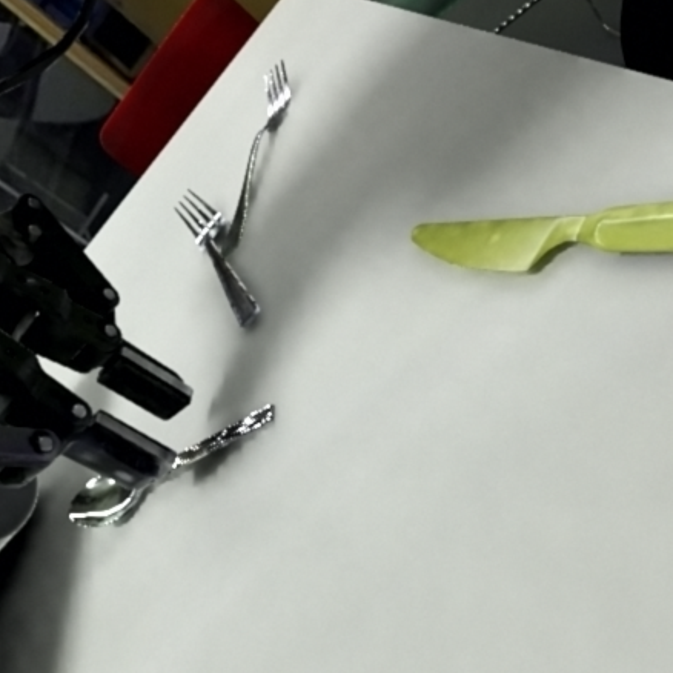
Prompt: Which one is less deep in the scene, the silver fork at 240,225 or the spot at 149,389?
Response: the spot at 149,389

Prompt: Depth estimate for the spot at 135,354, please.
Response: 0.256 m

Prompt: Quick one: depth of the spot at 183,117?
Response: 1.584 m

